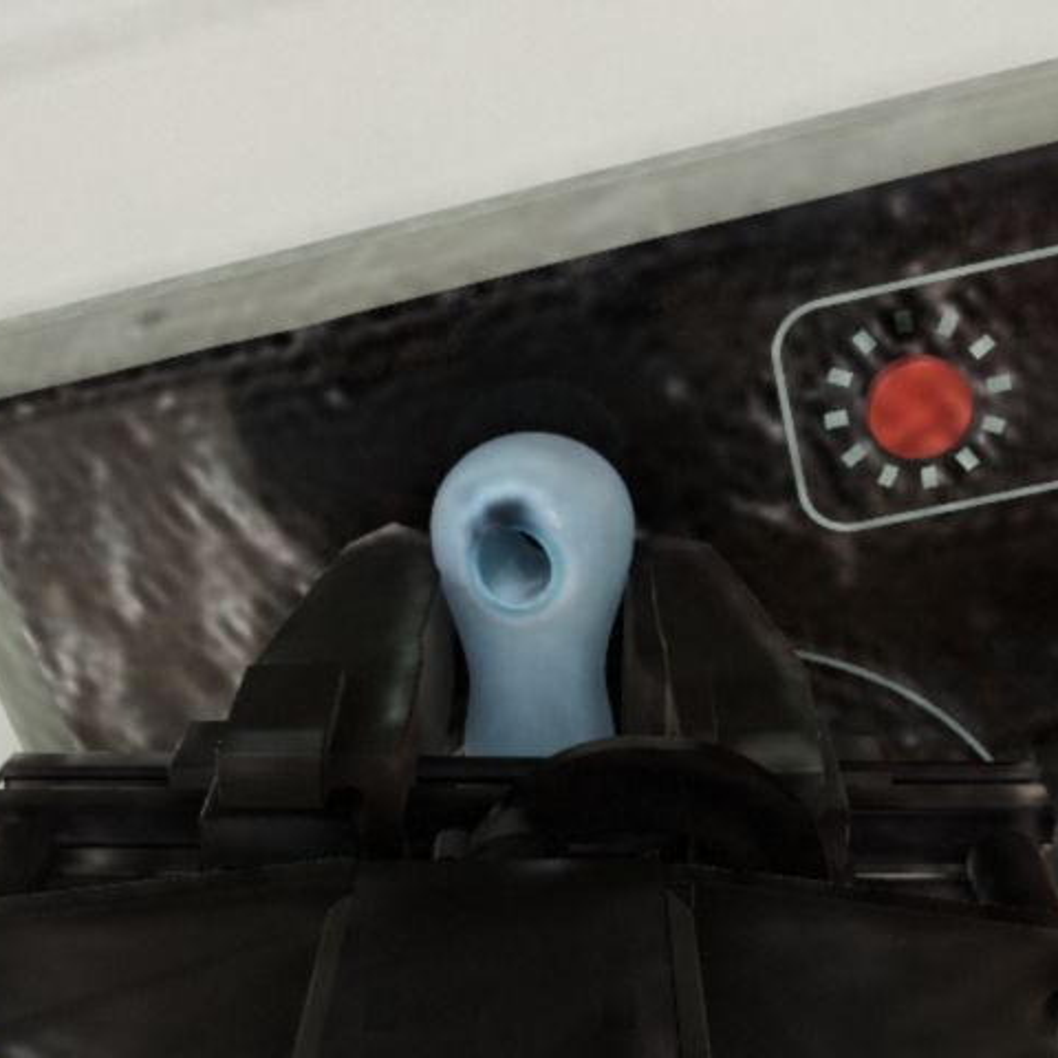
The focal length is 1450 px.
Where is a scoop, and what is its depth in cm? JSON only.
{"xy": [527, 651], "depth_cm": 15.9}
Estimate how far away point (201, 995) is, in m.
0.116
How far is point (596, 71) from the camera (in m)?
0.158
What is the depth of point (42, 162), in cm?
16.2
